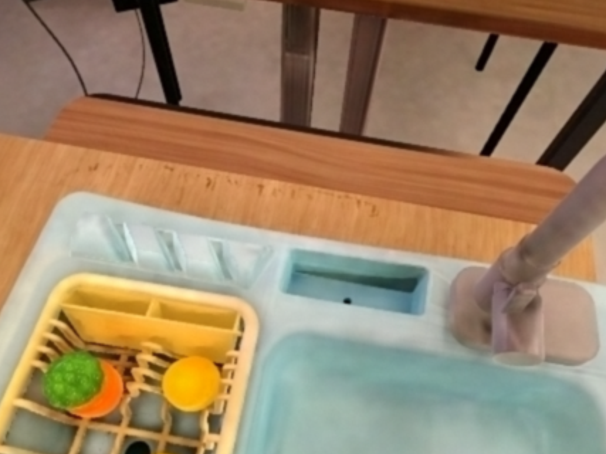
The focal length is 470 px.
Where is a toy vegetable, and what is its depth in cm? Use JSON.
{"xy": [84, 378], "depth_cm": 25.9}
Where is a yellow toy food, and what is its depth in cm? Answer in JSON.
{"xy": [193, 376], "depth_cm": 26.3}
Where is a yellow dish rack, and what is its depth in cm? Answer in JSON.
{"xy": [148, 318], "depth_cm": 28.4}
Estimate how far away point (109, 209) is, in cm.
32.4
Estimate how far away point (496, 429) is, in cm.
32.4
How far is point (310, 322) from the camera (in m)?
0.294
